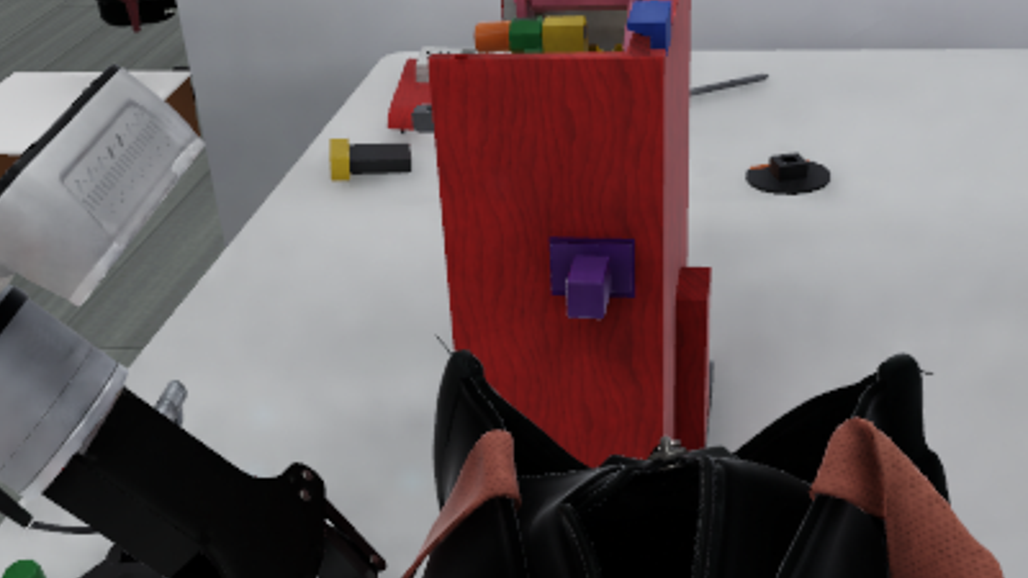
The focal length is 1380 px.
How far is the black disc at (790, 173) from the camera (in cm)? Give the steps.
True span ≈ 5.6 cm
Edges: (745, 173), (830, 173)
Span in the image = 830 − 745 = 85 px
Distance = focal length × true span / span in the image = 1380 × 5.6 / 85 = 90.9 cm
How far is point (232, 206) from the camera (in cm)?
141.5
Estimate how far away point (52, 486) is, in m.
0.474
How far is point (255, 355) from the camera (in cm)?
78.9
